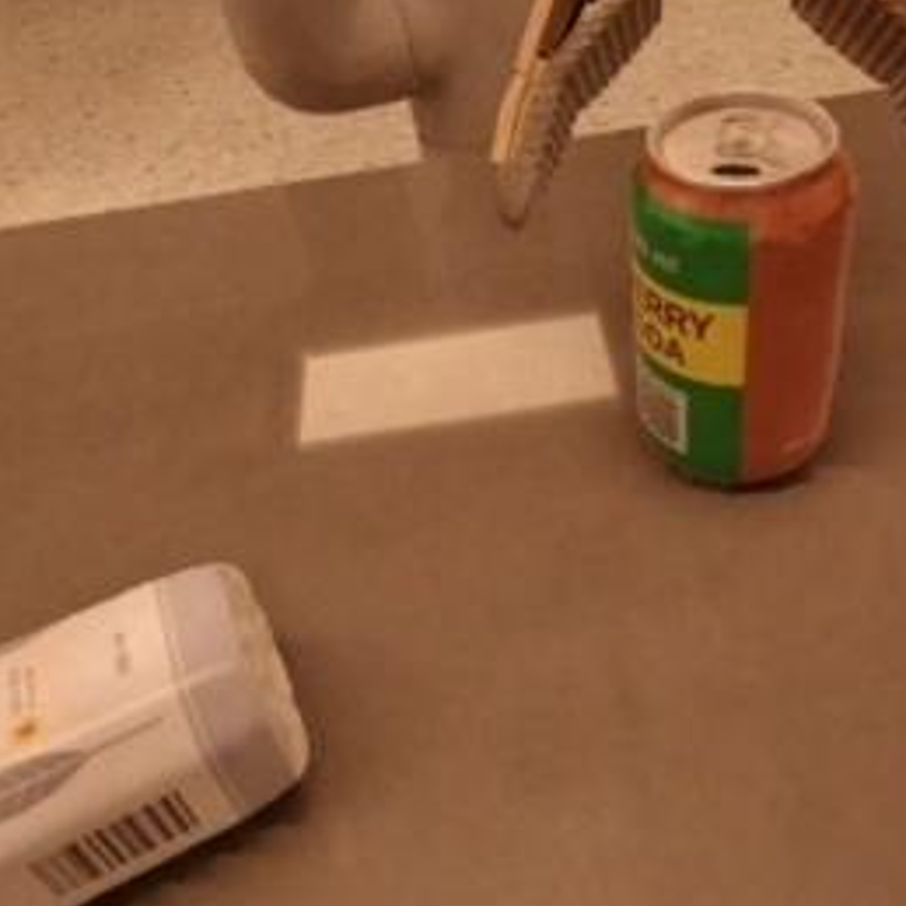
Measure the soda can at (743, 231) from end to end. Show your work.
Actual size ≈ 12.9 cm
Endpoints: (743, 87), (743, 482)
Size in the image = 482 - 87 = 395 px
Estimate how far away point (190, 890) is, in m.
0.262
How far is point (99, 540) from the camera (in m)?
0.361
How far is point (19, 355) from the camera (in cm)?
45.3
